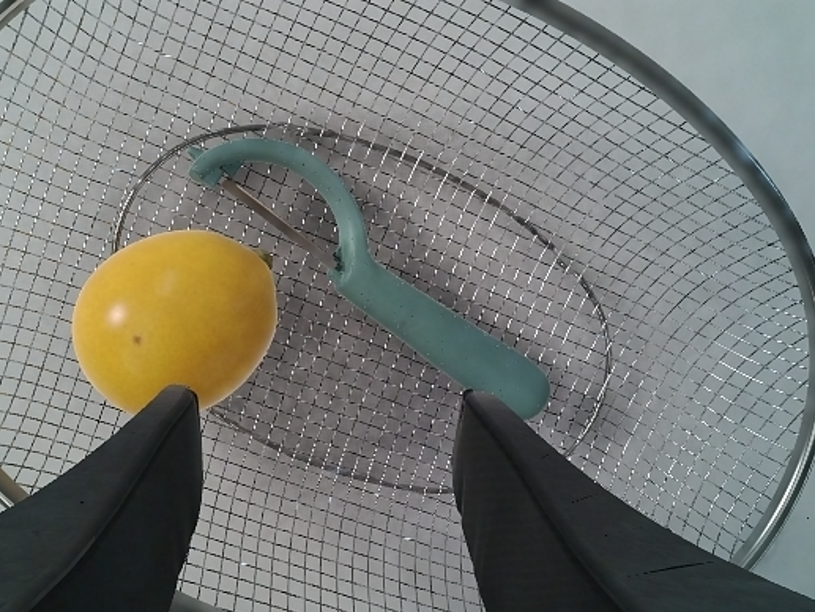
If the hand keeps moving straight where it points, how far until the fingertips are level with the teal green peeler near (393, 300), in cm? Digits only.
Answer: 10.8
Please estimate the fingertips' distance from the silver wire mesh basket near (800, 466). (in cm) Digits only.
Answer: 20.0
how far do I still have to push forward to be even with pixel (708, 172)
(in cm) Digits only.
Answer: 17.8
How far does the hand have to reach forward to get level with the yellow lemon near (180, 298), in cm? Digits only.
Answer: 6.3
Are your fingers closer to pixel (692, 63) or pixel (70, 254)?
Answer: pixel (70, 254)
Tell me whether the teal green peeler near (393, 300) is left or right of the end effector.
Answer: right
